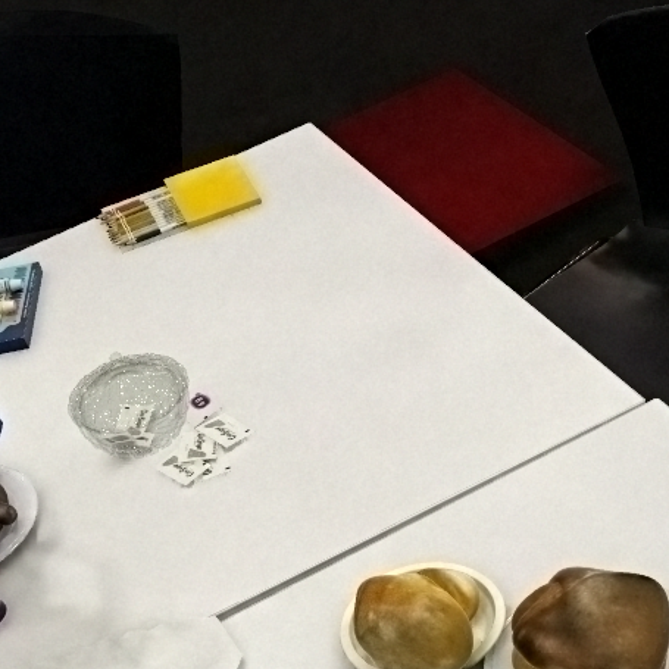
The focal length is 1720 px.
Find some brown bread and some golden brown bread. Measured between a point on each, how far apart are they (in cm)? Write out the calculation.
Brown bread: at (591, 615), depth ≈ 134.2 cm
Golden brown bread: at (402, 627), depth ≈ 142.2 cm
Offset across the image ≈ 14.2 cm
Depth offset = 142.2 - 134.2 = 8.0 cm
Distance = sqrt(offset across the image^2 + depth offset^2) = sqrt(14.2^2 + 8.0^2) = 16.3 cm
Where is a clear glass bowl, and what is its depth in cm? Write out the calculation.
Pixel: (150, 441)
Opposite edges: (94, 448), (186, 415)
Size in the image = sqrt((186 - 94)^2 + (448 - 415)^2) = 98 px
Actual size ≈ 10.2 cm
Depth = focal length * actual size / size in the image = 1720 * 10.2 / 98 = 179.0 cm
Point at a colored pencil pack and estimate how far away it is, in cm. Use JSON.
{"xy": [215, 197], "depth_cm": 212.3}
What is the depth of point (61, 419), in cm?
186.8
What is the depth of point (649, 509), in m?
1.559
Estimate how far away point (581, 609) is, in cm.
134.8
